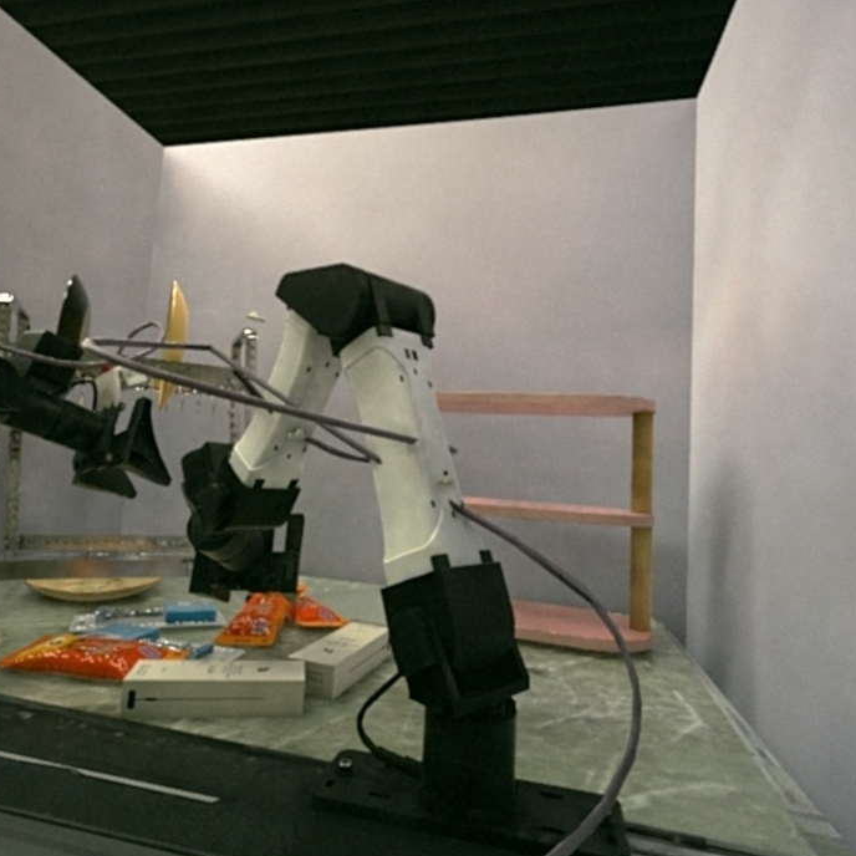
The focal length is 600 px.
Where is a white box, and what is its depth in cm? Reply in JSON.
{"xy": [152, 678], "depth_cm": 55.2}
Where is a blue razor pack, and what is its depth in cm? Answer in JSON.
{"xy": [173, 616], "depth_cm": 82.3}
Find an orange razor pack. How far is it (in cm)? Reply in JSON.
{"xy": [263, 625], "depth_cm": 79.9}
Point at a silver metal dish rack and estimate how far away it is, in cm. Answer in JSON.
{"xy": [130, 570], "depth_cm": 90.6}
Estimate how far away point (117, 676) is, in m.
0.614
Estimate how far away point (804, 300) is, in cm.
64.4
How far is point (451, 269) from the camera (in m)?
1.278
